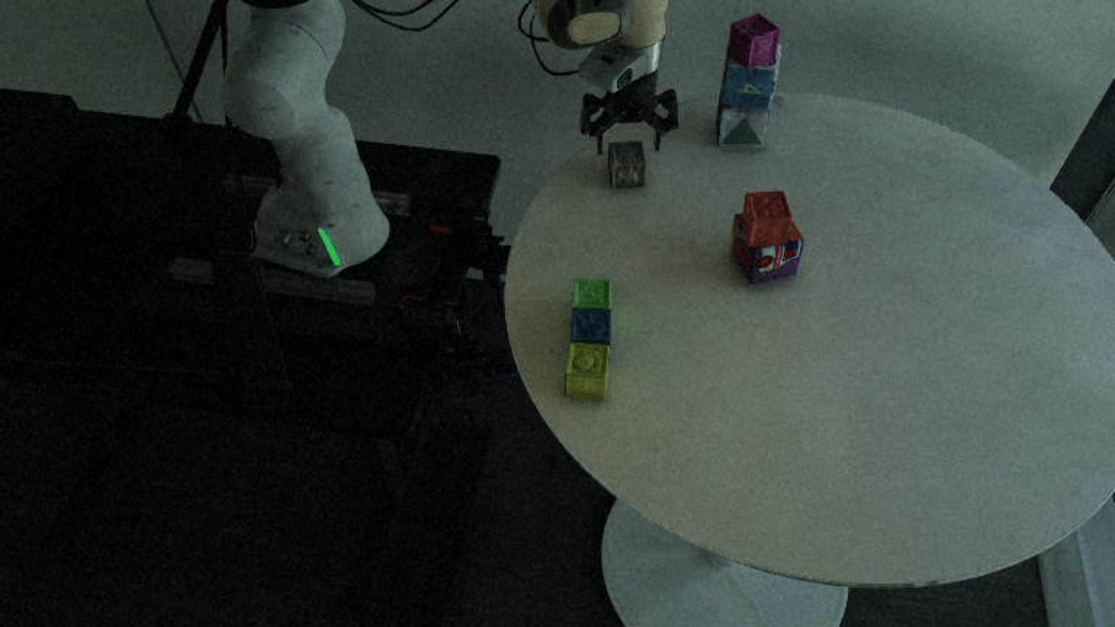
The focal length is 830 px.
> Planning a pinch grasp: is the magenta block at (757, 29) narrower than the 0.03 m finger gap? (yes/no)
no
> Can you tell whether the yellow block at (593, 365) is broader than 0.04 m? (yes/no)
yes
> How far back from the lens is the yellow block at (593, 365)?
Close to 1.09 m.
